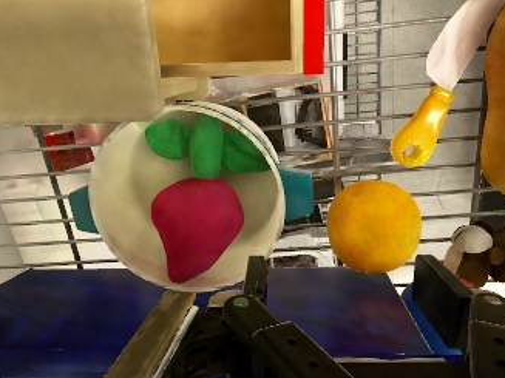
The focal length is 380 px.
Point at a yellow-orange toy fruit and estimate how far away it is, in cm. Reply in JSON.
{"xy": [359, 233], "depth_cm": 23.6}
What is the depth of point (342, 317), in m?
0.23
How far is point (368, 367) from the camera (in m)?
0.09
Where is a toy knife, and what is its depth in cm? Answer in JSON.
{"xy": [445, 53], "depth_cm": 24.6}
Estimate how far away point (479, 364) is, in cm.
8.4
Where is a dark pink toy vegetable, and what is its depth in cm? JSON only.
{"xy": [193, 233], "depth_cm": 24.5}
